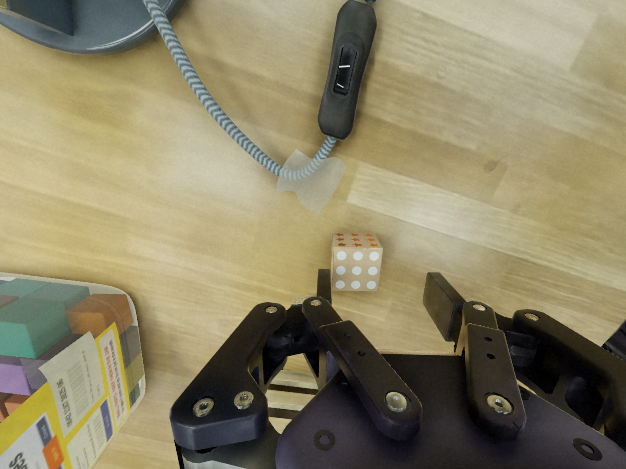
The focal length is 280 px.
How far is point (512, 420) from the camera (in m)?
0.064
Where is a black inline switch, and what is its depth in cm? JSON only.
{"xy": [338, 83], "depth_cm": 14.0}
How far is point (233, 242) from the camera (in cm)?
19.6
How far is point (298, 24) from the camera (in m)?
0.149
